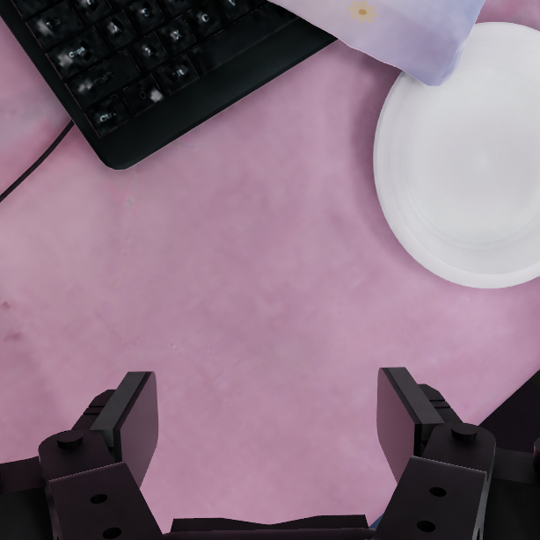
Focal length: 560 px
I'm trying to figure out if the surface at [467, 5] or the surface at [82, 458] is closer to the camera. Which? The surface at [82, 458].
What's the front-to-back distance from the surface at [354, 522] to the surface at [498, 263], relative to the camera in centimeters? 30.8 cm.
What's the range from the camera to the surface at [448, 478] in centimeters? 8.8 cm.
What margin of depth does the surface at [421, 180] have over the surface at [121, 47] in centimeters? 6.0 cm.
